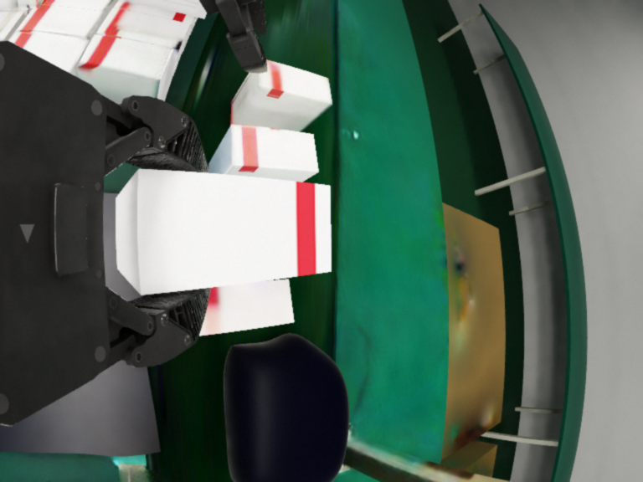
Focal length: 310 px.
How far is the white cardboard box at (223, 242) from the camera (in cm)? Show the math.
Physical size ~ 6.2 cm
Edges: (222, 174), (224, 285)
Apparent size = sqrt((224 - 222)**2 + (285 - 174)**2) = 111 px
Depth = focal length * physical size / apparent size = 310 * 6.2 / 111 = 17.3 cm
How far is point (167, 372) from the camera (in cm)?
38.5
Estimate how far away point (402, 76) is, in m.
0.89
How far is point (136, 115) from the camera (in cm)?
9.8
